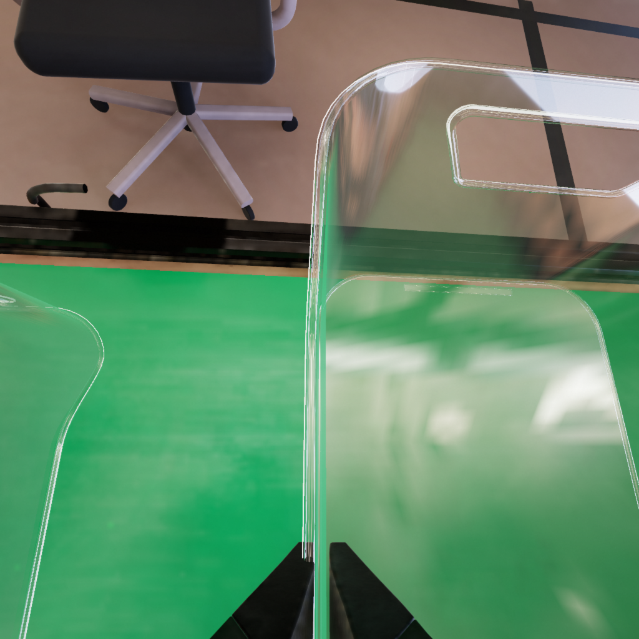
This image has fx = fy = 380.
- point <166, 599> camera depth: 170 mm.
- point <11, 261> camera depth: 213 mm.
- point <70, 500> camera depth: 177 mm.
- point <193, 375> camera depth: 202 mm.
- point <150, 367> camera depth: 201 mm.
- point <268, 619> camera depth: 60 mm.
